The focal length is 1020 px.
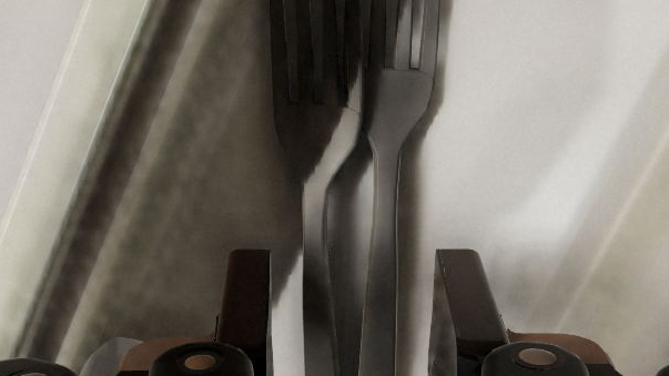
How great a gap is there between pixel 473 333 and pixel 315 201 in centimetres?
4.5

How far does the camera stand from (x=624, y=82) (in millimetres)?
165

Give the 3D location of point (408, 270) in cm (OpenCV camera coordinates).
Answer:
(1.3, 1.4, 17.5)

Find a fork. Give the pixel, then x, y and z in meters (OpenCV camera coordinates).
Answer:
[318,131], at (-0.002, -0.009, 0.163)

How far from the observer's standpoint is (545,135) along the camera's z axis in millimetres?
168

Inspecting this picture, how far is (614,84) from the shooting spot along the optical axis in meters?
0.17

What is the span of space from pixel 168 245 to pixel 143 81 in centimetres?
4.9

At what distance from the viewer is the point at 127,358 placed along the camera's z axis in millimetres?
127

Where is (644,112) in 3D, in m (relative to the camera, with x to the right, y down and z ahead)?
(0.051, -0.012, 0.167)

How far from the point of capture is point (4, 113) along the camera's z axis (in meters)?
0.13

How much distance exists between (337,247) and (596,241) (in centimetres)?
4.4

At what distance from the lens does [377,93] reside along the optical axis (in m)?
0.16

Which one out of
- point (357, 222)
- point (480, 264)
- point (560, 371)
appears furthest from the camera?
point (357, 222)

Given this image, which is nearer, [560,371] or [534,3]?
[560,371]

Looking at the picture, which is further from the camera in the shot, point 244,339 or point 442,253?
point 442,253

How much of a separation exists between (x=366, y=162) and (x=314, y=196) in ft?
0.04

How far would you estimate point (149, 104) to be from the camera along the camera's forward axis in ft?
0.43

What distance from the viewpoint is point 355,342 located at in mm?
179
